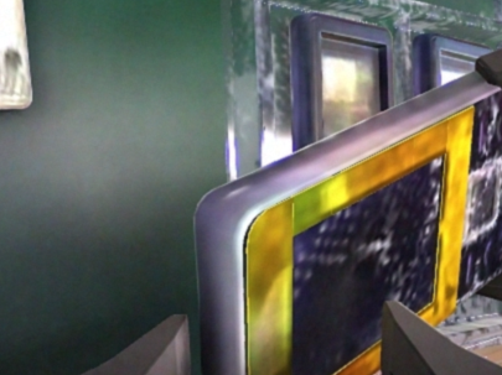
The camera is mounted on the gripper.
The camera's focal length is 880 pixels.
Operator: So if I just push forward from here, do I pass within 4 centimetres of the point at (34, 157)? Write 1 for yes and 0 for no.
Robot: 0
Operator: Tool tip moves 7 centimetres along its heading. Still short of the point at (34, 157) afterwards? Write 1 for yes and 0 for no.
Robot: 1
